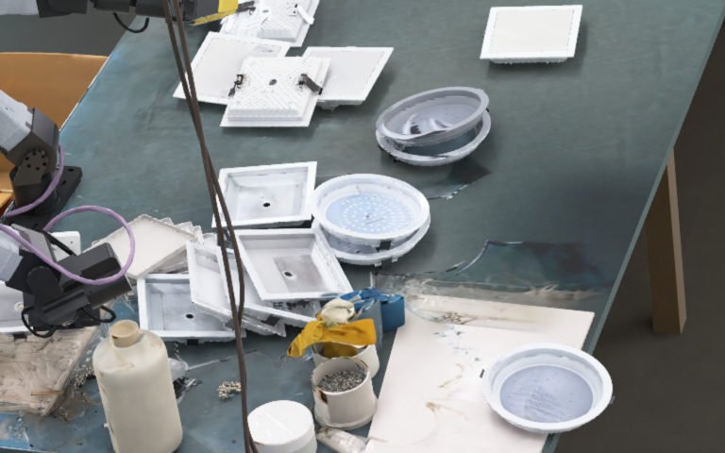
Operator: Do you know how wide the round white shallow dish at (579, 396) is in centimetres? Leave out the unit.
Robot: 17
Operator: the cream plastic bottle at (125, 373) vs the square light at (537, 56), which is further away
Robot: square light
